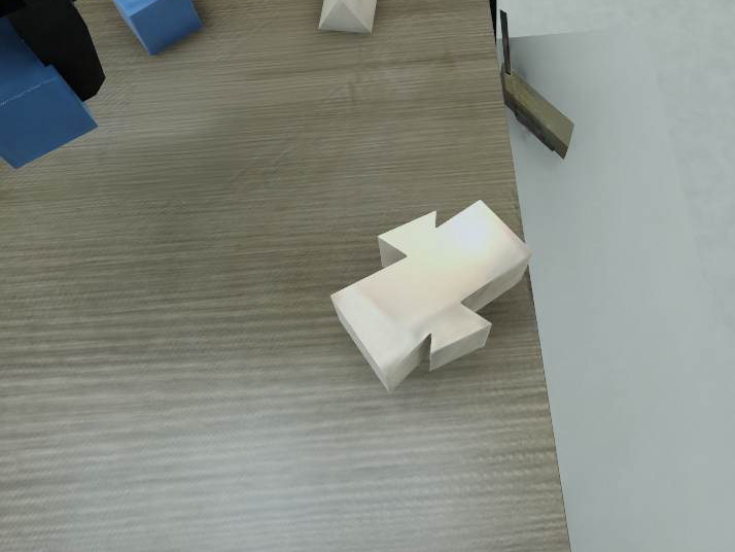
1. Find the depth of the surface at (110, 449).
30.1cm
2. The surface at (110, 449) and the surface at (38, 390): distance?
4.1cm
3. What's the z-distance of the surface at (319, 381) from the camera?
30.4cm
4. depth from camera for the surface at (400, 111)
34.2cm
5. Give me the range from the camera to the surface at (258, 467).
29.5cm
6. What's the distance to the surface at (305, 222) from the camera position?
32.7cm
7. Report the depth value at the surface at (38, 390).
31.1cm
